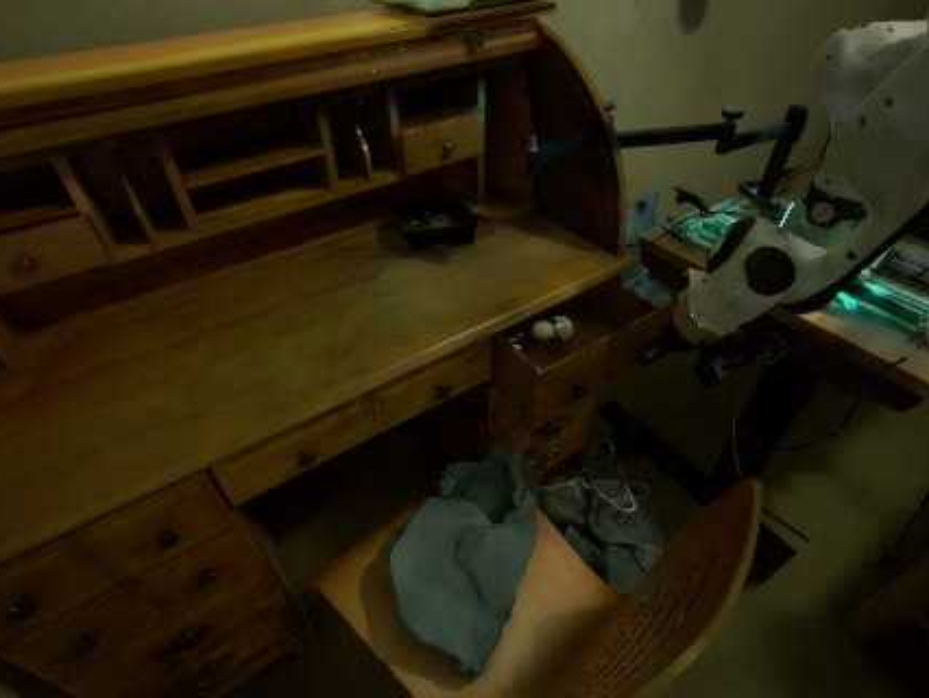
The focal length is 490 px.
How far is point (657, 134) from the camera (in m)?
0.972
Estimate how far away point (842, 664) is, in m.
1.147
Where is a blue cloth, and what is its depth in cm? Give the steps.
Pixel: (483, 548)
Opposite edges: (419, 640), (514, 451)
Span in pixels = sqrt((514 - 419)^2 + (640 - 451)^2) = 212 px
Real span ≈ 36.9 cm
Distance from the camera = focal length * real span / span in pixels = 490 * 36.9 / 212 = 85.3 cm
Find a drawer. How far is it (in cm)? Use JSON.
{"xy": [77, 568], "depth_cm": 70.1}
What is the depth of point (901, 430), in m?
1.628
